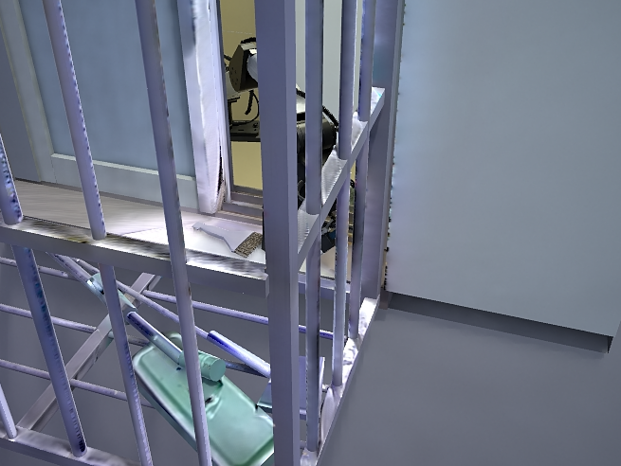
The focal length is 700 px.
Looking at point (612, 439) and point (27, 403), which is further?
point (27, 403)

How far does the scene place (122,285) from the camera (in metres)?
1.25

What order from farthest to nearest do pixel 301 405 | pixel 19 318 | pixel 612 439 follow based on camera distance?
pixel 19 318 > pixel 612 439 > pixel 301 405

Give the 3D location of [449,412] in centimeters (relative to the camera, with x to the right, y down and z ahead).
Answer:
(27.5, 35.5, 139.5)

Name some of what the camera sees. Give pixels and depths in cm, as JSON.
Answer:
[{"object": "window sash", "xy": [219, 36], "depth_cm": 128.3}, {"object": "light purple squeegee", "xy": [265, 404], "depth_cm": 102.2}]

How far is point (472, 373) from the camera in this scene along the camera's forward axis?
4.329 feet

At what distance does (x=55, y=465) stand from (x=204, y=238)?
105.4 cm

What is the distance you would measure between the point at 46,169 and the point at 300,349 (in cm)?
68.1

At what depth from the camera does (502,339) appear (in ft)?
4.11

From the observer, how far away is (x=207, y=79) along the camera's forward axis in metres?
1.28

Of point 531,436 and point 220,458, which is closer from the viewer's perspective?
point 220,458

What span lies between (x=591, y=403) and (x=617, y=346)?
5.69 inches

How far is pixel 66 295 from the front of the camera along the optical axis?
5.159 ft

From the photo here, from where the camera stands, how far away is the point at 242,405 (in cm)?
101.7

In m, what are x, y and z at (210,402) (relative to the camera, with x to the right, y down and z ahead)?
(-0.145, 0.247, 1.022)

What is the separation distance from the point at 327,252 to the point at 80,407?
2.898 feet

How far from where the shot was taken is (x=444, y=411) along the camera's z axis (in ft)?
4.59

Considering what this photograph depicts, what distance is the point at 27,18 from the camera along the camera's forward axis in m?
1.34
